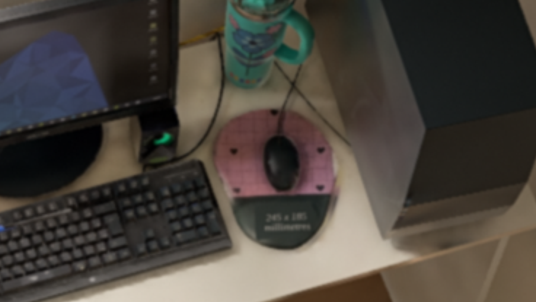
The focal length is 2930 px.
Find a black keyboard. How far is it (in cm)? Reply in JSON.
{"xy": [5, 270], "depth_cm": 442.8}
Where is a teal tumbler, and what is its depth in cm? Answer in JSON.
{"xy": [246, 43], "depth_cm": 447.5}
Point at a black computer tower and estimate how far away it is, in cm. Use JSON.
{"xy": [466, 54], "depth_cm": 417.5}
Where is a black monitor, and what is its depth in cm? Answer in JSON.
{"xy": [34, 73], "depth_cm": 435.7}
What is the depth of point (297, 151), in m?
4.55
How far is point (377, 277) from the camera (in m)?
5.34
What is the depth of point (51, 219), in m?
4.46
